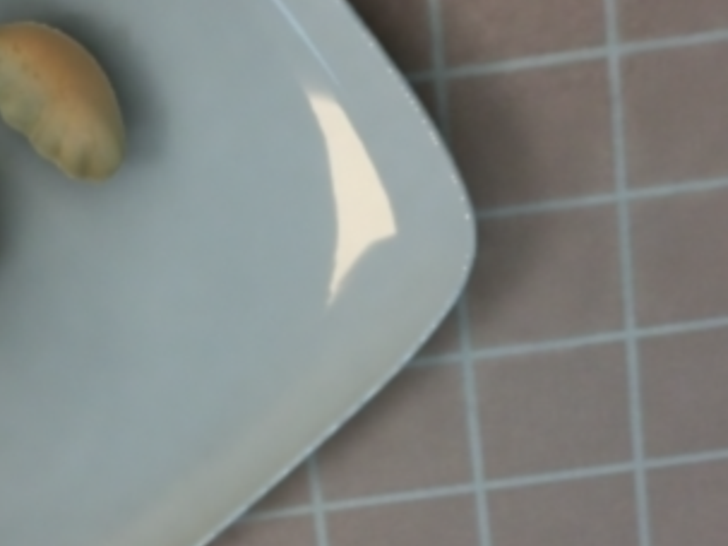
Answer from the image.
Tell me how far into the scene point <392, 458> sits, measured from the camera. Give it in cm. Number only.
36.6
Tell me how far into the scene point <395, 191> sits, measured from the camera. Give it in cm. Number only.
33.8
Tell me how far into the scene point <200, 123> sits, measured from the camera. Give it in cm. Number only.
34.1
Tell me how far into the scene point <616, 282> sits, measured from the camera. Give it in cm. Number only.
36.2
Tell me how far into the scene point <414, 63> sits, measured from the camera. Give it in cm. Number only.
34.8
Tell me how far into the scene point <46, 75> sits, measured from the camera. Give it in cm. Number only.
31.6
